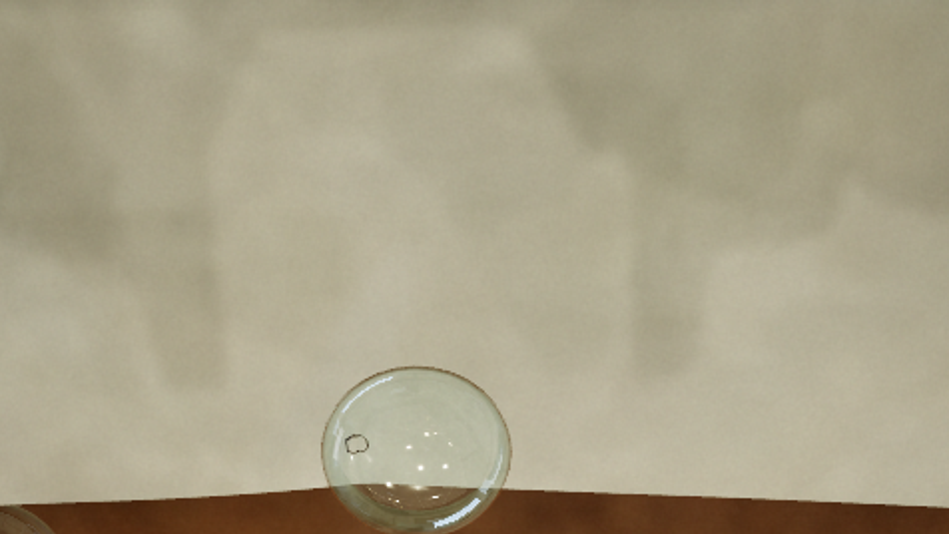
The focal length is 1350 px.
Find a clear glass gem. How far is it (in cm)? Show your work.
Position in the image: (453, 453)
Opposite edges: (320, 452), (511, 452)
Apparent size = 511 - 320 = 191 px
True size ~ 2.0 cm
Depth = focal length * true size / apparent size = 1350 * 2.0 / 191 = 14.1 cm
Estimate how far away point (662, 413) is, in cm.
14.2
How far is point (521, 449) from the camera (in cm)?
14.4
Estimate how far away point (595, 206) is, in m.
0.13
